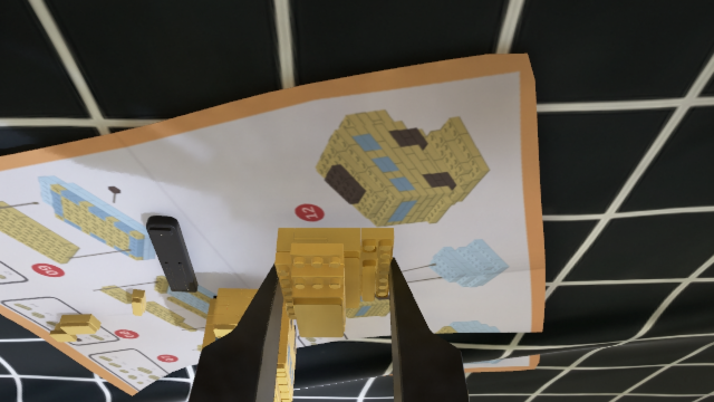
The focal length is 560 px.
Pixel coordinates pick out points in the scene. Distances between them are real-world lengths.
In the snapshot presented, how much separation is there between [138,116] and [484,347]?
0.157 meters

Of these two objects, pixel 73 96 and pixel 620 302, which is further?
pixel 620 302

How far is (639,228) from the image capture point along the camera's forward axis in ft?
0.536

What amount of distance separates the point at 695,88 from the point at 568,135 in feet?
0.089

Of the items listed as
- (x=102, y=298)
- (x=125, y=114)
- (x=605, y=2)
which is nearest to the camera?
(x=605, y=2)

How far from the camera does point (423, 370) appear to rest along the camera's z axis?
0.348 feet

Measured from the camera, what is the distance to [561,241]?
0.169 meters

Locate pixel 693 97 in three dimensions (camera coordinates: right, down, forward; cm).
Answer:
(7.3, -2.3, 12.2)

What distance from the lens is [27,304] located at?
0.659 feet

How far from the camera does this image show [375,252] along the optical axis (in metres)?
0.132

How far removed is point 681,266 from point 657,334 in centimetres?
4.3

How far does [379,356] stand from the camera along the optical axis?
0.747ft

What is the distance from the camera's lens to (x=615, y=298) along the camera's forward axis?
19.8cm

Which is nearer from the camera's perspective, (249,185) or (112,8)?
(112,8)

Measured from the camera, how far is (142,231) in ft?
0.534

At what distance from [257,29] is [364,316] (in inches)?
4.96

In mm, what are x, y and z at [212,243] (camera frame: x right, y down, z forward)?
(-43, 13, 168)
